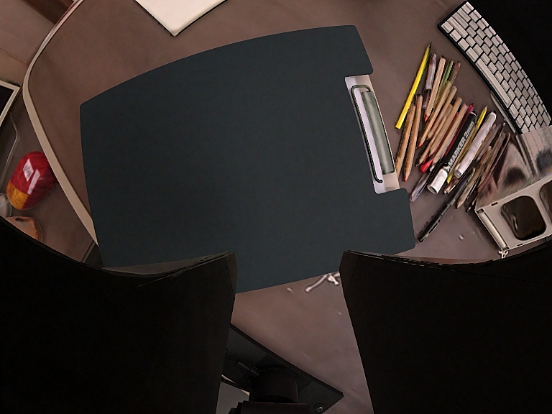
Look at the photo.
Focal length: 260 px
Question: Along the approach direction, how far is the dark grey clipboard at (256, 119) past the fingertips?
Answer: The dark grey clipboard at (256, 119): 15.2 cm.

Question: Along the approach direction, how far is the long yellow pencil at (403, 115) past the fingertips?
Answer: The long yellow pencil at (403, 115): 23.3 cm.

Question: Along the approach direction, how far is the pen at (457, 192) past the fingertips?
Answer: The pen at (457, 192): 17.7 cm.

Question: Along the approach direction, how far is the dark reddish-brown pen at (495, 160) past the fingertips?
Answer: The dark reddish-brown pen at (495, 160): 20.4 cm.

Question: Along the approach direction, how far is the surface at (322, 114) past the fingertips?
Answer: The surface at (322, 114): 15.5 cm.

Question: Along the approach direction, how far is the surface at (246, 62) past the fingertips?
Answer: The surface at (246, 62): 18.5 cm.

